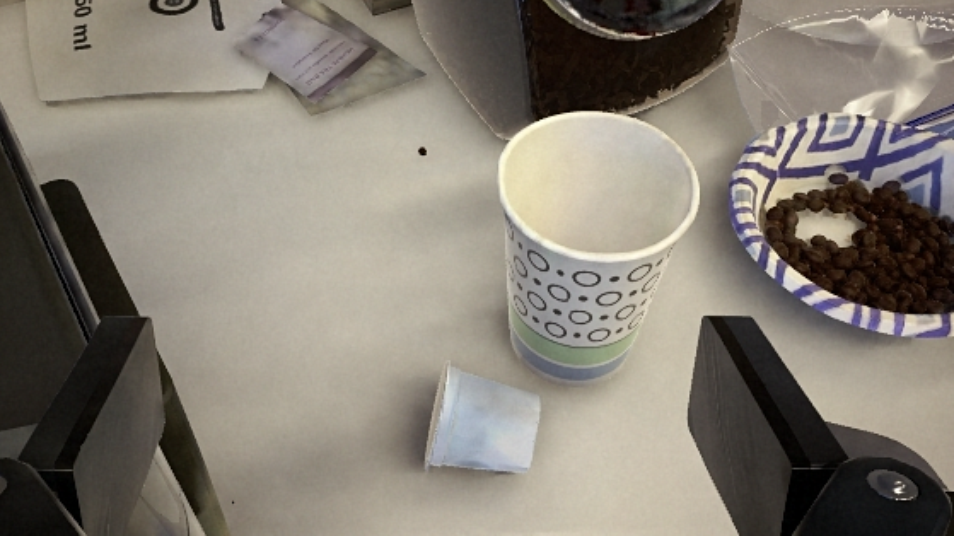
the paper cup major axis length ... 12.8 cm
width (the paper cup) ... 7.5 cm
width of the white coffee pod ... 4.6 cm
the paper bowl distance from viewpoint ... 50.6 cm
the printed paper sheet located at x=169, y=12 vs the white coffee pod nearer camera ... the white coffee pod
